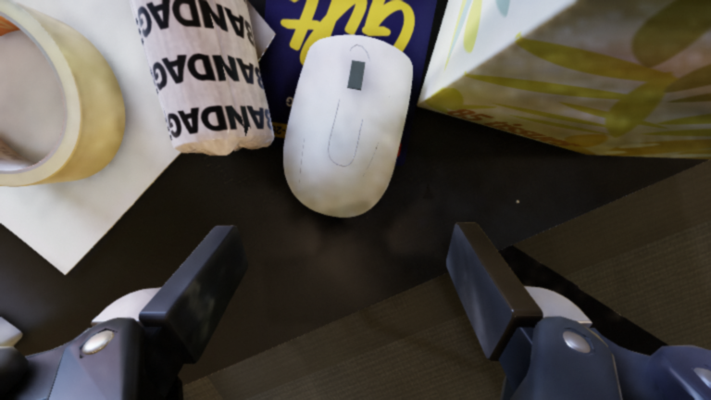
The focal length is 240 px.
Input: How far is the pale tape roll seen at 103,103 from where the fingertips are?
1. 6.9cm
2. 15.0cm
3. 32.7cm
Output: 2
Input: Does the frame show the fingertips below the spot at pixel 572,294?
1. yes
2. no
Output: 2
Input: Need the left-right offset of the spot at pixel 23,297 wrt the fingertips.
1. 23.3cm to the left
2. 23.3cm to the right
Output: 1
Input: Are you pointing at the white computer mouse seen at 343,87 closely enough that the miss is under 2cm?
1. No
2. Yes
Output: 1
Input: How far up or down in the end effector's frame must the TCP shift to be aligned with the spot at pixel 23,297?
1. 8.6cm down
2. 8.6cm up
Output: 1
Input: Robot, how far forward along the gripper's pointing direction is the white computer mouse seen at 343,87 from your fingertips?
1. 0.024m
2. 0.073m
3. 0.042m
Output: 3
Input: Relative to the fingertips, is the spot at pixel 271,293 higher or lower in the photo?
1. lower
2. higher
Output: 1
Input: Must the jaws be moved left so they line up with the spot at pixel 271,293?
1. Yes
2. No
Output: 1
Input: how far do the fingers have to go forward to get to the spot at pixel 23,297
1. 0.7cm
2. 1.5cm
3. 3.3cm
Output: 3
